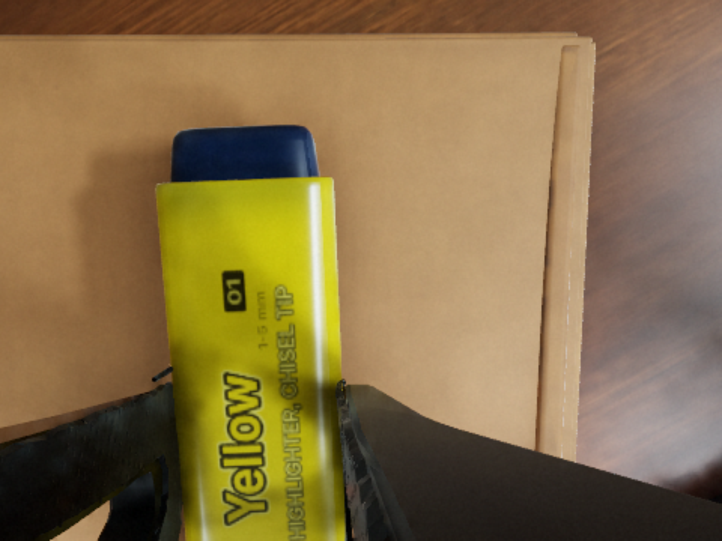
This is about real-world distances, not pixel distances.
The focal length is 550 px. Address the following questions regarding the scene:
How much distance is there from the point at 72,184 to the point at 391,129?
0.188 feet

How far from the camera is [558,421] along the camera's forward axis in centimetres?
10.0

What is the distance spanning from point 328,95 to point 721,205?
0.541 feet

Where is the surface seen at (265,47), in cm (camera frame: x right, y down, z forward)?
(-1.6, -3.8, 9.4)

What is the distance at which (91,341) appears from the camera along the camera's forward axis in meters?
0.100

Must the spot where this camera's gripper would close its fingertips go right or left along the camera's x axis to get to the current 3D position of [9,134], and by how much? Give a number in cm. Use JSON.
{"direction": "left", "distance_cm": 4.8}

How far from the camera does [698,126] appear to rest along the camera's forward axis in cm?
19.3

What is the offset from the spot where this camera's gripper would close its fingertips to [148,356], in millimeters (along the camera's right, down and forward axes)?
(-25, -9, 16)

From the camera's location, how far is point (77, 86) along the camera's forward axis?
0.095 meters

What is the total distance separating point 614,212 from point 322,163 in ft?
0.453

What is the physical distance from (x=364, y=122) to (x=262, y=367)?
0.046 meters

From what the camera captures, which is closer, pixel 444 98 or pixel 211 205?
pixel 211 205

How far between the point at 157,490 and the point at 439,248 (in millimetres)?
58

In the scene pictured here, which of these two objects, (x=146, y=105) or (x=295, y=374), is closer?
(x=295, y=374)

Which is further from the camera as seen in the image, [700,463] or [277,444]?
[700,463]

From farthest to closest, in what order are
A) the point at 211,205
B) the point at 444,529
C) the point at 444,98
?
the point at 444,98, the point at 211,205, the point at 444,529

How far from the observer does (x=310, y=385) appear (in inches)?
2.93

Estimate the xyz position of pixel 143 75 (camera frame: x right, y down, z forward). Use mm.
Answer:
(-38, -34, 95)

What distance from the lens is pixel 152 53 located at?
9.4 cm

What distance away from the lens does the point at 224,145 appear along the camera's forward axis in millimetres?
71

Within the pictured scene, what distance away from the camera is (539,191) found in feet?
0.317

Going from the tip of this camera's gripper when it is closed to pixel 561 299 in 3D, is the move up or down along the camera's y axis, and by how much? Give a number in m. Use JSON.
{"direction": "up", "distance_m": 0.019}

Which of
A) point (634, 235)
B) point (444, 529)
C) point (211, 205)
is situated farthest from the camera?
point (634, 235)

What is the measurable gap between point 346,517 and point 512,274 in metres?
0.050

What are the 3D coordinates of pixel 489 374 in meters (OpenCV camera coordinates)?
(0.023, 0.019, 0.100)

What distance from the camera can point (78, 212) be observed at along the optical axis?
0.097 m

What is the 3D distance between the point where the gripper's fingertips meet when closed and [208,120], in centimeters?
5.3
